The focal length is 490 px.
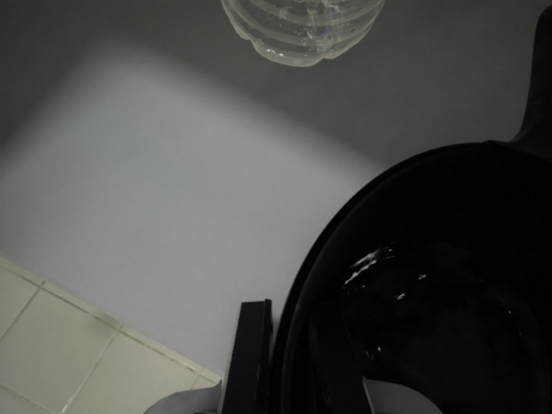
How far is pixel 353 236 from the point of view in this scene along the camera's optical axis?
0.379ft

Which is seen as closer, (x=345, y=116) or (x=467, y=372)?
(x=467, y=372)

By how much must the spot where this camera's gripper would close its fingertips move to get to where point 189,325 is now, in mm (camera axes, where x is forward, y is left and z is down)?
(43, 29, 7)

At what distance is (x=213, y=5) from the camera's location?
0.657 feet

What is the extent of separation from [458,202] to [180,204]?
0.088 meters

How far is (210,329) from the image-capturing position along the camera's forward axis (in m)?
0.149

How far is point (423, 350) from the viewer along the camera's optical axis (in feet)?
0.407

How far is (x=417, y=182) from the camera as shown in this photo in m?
0.112

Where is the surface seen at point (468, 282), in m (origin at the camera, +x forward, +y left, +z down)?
(0.136, -0.054, 0.021)

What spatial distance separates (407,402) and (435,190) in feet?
0.192

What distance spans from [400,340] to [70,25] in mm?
163

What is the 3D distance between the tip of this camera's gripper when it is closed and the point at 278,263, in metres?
0.056

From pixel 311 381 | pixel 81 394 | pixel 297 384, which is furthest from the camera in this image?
pixel 81 394

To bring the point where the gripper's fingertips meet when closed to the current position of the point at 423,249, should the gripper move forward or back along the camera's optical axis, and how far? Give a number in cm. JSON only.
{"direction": "forward", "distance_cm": 3.0}

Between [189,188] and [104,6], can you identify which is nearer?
[189,188]

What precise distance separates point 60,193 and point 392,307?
0.360ft

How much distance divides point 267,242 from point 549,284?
0.272 feet

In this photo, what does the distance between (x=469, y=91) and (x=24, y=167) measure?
172 millimetres

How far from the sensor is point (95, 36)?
7.30 inches

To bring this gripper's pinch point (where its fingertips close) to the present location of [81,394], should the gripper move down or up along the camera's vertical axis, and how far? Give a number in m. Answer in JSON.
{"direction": "down", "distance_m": 0.184}

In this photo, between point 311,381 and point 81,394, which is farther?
point 81,394

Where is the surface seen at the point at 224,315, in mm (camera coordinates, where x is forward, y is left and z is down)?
(152, 16, 34)

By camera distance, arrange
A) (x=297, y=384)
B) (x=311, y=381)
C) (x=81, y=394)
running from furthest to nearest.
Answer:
(x=81, y=394)
(x=297, y=384)
(x=311, y=381)

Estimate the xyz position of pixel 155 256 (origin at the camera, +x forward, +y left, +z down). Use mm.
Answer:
(156, 38, 16)

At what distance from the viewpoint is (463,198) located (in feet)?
0.404

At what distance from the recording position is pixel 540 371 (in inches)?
4.97

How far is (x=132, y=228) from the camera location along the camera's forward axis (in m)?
0.158
